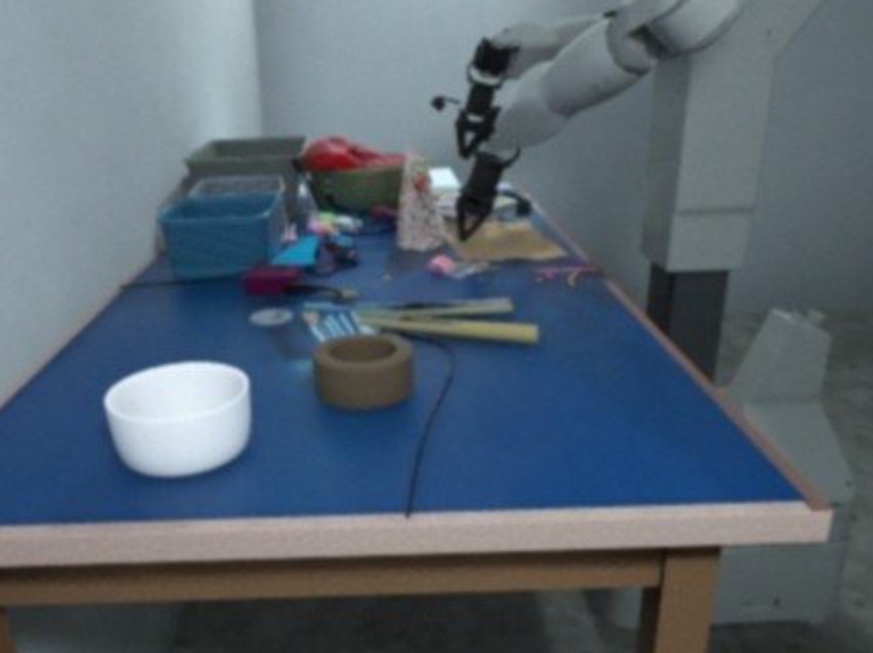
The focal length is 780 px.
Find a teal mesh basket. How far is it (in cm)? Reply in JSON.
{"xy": [251, 222], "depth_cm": 134.5}
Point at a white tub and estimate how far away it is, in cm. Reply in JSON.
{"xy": [152, 424], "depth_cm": 71.9}
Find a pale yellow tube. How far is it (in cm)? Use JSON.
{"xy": [417, 324], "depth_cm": 107.7}
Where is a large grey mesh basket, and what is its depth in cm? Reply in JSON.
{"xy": [281, 152], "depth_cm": 215.2}
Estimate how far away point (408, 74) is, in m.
3.26
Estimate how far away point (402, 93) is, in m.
3.29
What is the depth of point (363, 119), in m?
3.33
